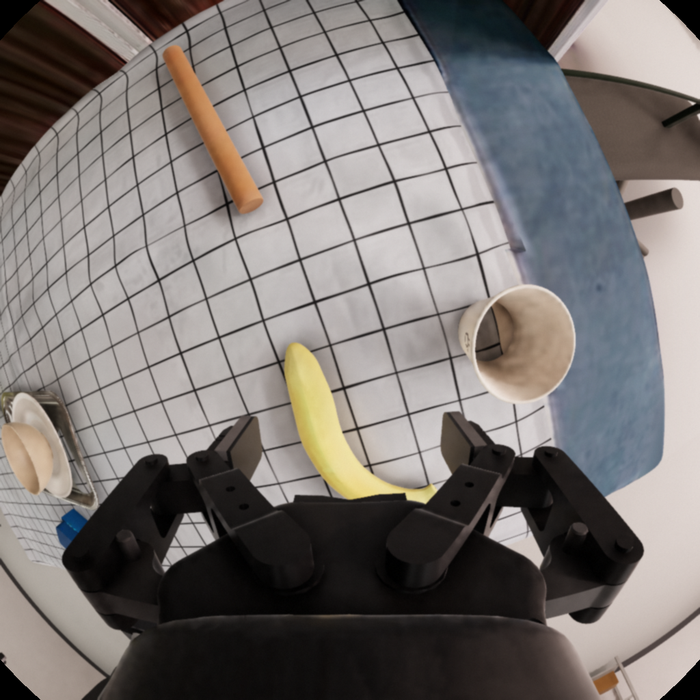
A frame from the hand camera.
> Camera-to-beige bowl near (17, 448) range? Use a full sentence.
The beige bowl near (17, 448) lies at roughly 30.6 cm from the camera.
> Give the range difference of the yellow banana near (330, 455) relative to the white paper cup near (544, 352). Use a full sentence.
Taking the white paper cup near (544, 352) as the reference, the yellow banana near (330, 455) is farther away by 5.0 cm.
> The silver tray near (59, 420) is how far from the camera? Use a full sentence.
The silver tray near (59, 420) lies at roughly 32.2 cm from the camera.
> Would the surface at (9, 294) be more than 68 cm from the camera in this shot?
no
